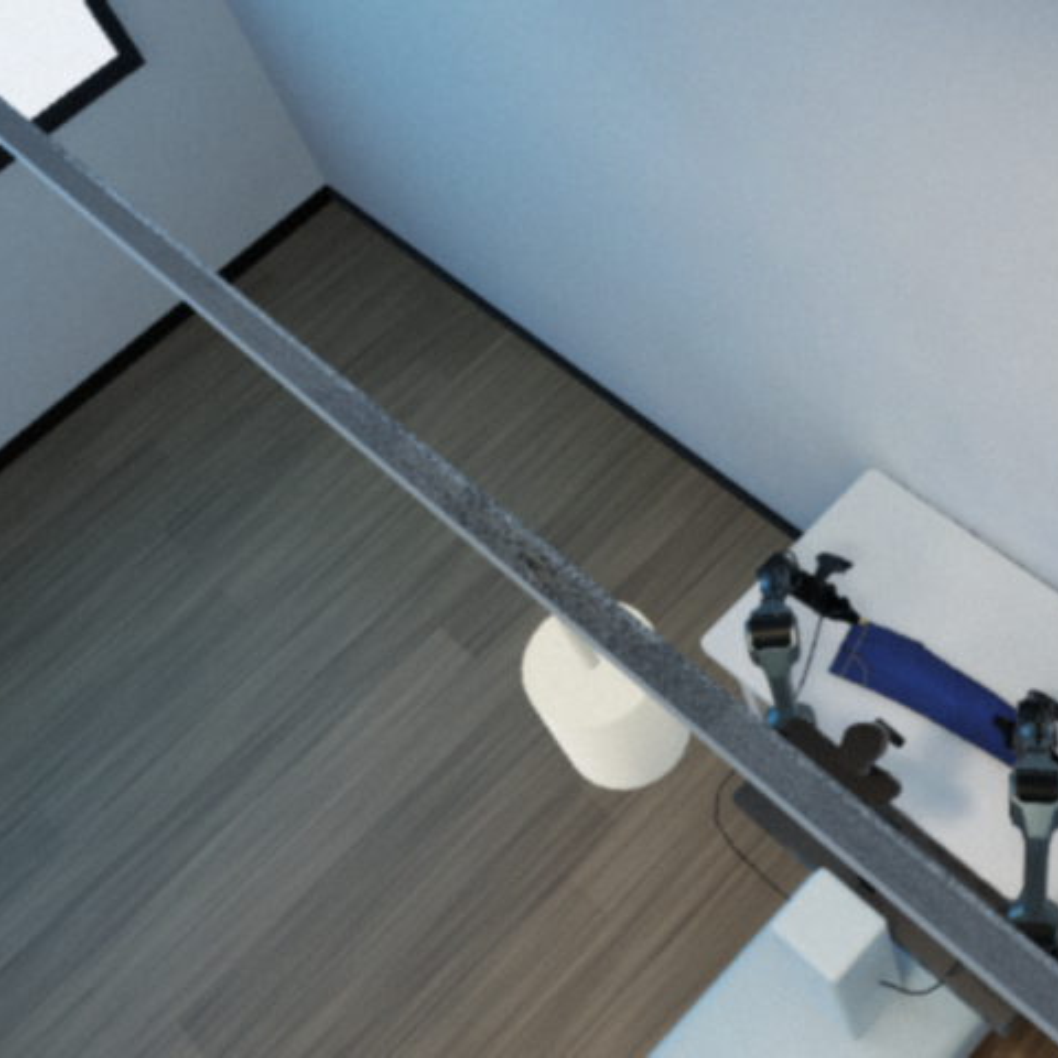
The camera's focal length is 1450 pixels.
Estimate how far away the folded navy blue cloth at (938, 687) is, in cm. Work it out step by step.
Physical size ~ 12.6 cm
Edge pixels: (923, 715), (950, 665)
Size in the image = sqrt((950 - 923)**2 + (715 - 665)**2) = 57 px
Depth = focal length * physical size / size in the image = 1450 * 12.6 / 57 = 320.5 cm
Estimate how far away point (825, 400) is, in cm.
333.0
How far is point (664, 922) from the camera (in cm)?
368.0
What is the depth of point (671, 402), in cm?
413.7
